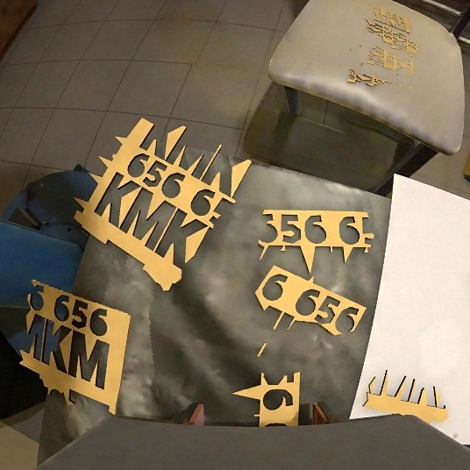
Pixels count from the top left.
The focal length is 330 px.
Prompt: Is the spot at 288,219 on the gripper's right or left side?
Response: right

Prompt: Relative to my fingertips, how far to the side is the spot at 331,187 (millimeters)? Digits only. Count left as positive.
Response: -55

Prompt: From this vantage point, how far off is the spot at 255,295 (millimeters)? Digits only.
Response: 222

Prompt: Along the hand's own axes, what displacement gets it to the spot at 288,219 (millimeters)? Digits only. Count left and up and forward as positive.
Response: (-22, 130, 23)

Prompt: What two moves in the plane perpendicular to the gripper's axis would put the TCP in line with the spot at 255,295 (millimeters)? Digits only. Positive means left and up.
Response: (1, 77)

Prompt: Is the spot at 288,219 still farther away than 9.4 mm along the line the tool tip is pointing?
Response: yes

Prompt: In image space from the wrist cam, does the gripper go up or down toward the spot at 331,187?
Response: up

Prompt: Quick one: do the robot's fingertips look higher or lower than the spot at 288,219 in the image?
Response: lower

